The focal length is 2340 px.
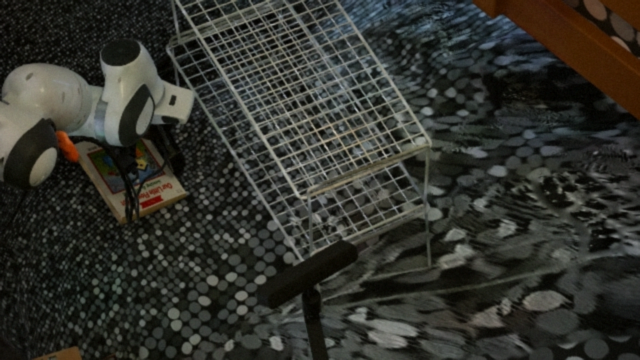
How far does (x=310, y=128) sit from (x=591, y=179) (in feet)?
1.727

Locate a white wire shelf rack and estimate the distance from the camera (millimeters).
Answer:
(408, 152), 3853 millimeters

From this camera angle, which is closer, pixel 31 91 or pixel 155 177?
pixel 31 91

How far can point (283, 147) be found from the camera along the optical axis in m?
4.301

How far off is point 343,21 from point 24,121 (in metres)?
1.002

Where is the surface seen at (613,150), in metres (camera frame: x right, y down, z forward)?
(0.535, -0.054, 4.268)

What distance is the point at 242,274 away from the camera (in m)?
4.129

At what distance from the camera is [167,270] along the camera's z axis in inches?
163.50

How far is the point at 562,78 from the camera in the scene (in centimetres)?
439.7

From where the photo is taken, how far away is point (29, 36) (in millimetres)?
4272

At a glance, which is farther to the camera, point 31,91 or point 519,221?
point 519,221

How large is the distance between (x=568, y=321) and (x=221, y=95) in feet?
2.662

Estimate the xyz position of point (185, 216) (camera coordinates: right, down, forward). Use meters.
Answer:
(-0.242, 0.066, 4.213)

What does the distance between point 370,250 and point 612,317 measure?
44.4 cm

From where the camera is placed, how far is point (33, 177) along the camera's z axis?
361.0cm

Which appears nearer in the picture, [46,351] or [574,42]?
[574,42]

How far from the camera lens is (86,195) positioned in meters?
4.259

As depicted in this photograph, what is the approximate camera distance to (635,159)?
13.968 feet
